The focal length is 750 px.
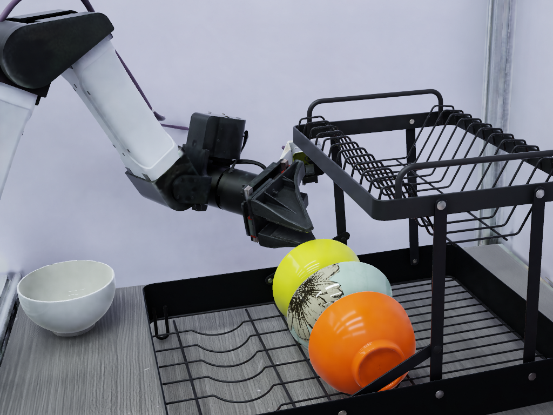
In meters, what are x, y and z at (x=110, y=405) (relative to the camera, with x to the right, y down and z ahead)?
(-0.175, 0.209, 0.794)

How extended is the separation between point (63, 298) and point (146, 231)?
189mm

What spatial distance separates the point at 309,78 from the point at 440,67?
201 millimetres

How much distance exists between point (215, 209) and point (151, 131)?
10.79 inches

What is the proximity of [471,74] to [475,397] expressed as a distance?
58.7 centimetres

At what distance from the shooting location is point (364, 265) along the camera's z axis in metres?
0.804

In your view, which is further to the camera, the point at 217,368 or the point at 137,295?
the point at 137,295

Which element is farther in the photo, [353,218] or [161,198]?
[353,218]

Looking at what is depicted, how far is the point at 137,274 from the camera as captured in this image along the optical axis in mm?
1154

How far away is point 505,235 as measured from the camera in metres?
0.673

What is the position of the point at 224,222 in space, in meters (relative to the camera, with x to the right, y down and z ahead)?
(-0.079, 0.023, 1.150)

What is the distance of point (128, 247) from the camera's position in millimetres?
1136

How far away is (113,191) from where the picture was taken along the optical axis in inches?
43.40

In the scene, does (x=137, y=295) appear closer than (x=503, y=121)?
Yes

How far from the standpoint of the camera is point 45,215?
1096 millimetres

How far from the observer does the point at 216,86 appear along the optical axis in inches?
42.40

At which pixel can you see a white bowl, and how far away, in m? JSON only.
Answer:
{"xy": [68, 300], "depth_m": 0.882}

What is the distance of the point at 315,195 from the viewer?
45.75 inches
